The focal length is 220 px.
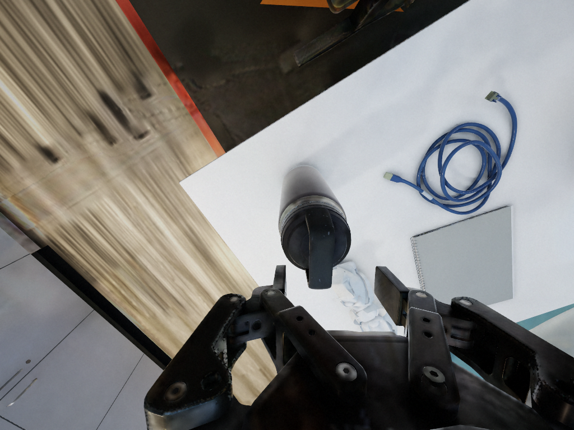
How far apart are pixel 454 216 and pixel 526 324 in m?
0.966

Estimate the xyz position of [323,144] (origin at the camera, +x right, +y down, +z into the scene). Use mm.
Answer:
(70, -135, 419)

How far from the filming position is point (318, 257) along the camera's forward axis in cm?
19.6

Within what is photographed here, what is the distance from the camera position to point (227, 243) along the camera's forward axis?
505 millimetres

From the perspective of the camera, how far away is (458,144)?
0.418m

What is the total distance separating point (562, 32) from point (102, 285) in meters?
2.150

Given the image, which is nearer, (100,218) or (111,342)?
(100,218)

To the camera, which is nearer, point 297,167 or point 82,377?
point 297,167

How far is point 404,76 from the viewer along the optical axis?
0.376 meters

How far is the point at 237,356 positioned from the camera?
0.105m

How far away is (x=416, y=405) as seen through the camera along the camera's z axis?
61mm

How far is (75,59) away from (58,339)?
1.409 meters

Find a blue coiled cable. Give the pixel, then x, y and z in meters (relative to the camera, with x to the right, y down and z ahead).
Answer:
(498, 166), at (0.384, -0.088, 0.398)

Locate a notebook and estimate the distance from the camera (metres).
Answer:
(445, 265), 0.514 metres

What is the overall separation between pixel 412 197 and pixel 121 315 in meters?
1.968

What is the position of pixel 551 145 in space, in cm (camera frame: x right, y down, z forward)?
(50.5, -13.3, 41.8)

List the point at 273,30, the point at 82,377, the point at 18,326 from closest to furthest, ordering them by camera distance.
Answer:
the point at 273,30, the point at 18,326, the point at 82,377

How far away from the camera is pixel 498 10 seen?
1.118ft

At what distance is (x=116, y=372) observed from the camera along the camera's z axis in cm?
135.3
